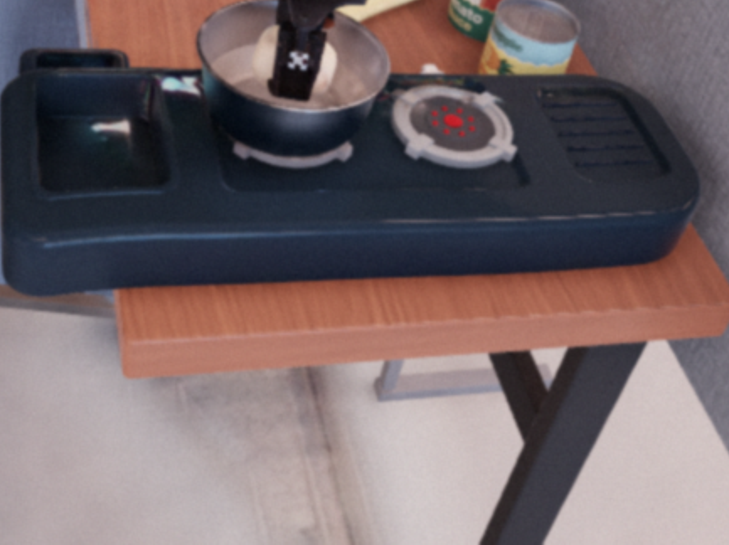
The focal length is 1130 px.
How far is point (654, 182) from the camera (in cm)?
74.9
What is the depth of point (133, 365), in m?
0.633
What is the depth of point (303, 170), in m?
0.693
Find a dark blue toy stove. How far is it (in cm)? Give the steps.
Location: (556, 148)
Edge pixels: (0, 173), (693, 162)
Size in the image = √((693 - 0)² + (173 - 162)²) = 693 px
True size ≈ 44.5 cm
Depth = focal length · true size / size in the image = 1130 · 44.5 / 693 = 72.6 cm
